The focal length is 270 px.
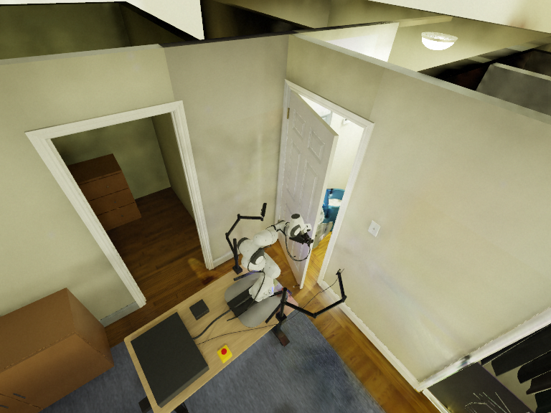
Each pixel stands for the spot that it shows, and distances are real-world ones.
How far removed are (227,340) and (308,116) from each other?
1831 mm

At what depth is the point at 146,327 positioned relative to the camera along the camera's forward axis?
80.53 inches

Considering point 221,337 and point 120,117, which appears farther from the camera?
point 221,337

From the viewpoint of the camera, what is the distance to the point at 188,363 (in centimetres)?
180.6

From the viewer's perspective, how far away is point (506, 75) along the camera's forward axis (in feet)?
5.571

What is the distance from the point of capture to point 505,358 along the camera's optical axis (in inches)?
72.40

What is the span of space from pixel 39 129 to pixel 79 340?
5.023 feet

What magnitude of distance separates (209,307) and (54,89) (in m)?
1.772

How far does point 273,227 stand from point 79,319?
1.738 m

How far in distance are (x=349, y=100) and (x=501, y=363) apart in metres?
2.141

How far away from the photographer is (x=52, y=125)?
1520 mm

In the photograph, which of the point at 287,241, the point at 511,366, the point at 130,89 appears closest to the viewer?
the point at 130,89

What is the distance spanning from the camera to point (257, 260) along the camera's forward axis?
1723mm

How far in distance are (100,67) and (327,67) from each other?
143.5 centimetres

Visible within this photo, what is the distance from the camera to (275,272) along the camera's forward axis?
1.974 metres

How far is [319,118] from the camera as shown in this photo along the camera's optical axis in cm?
193.8

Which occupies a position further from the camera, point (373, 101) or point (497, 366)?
point (497, 366)

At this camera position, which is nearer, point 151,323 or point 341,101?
point 341,101

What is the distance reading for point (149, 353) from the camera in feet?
6.022

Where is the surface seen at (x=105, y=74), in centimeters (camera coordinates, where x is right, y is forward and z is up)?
(-98.1, 153.3, 76.1)

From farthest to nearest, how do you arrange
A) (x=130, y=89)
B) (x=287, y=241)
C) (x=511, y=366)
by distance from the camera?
1. (x=287, y=241)
2. (x=511, y=366)
3. (x=130, y=89)

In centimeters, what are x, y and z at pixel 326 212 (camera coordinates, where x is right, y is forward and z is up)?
(70.0, 367.2, -8.4)

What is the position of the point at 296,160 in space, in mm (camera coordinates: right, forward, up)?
(199, 2491, 435)
